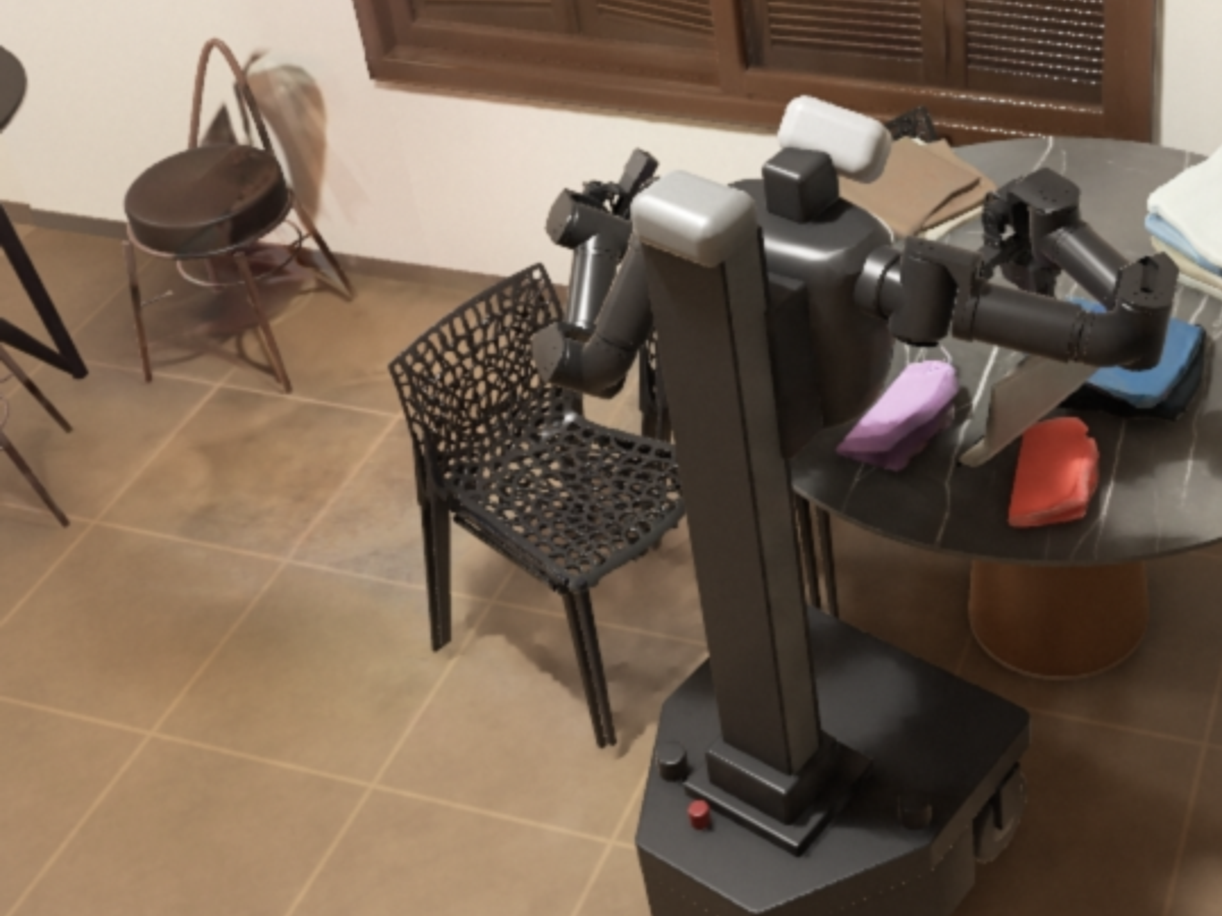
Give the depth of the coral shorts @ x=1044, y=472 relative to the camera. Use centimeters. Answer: 315
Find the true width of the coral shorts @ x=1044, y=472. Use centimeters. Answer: 14
